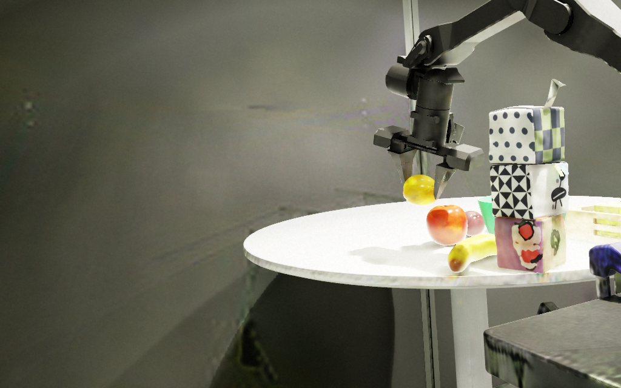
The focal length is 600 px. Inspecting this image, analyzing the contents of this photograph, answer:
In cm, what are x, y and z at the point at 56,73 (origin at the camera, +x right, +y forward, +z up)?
(-62.6, 146.9, 29.7)

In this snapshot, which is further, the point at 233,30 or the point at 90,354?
the point at 233,30

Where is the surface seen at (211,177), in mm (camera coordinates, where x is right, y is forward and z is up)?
(-275, 1662, 45)

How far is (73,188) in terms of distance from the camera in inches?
59.08

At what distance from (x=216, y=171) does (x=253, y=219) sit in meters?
0.178

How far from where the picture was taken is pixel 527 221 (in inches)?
33.92

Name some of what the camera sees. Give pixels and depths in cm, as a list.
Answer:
- patterned cube (515, 185): 86.7 cm
- red round fruit (446, 229): 108.9 cm
- yellow fruit (414, 193): 101.5 cm
- banana (474, 247): 94.1 cm

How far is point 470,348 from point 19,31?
129.6cm

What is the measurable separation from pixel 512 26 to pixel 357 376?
133.7 centimetres

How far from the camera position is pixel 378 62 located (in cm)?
189.1

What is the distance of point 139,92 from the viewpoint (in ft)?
5.124

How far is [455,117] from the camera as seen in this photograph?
2.042 meters

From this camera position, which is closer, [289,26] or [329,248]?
[329,248]

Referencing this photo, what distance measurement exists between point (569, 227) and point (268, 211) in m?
0.892

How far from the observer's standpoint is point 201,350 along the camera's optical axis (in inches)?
65.88

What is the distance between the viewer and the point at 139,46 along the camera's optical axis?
1.556 metres

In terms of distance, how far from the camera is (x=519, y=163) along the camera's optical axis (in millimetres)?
865

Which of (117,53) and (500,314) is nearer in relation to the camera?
(117,53)
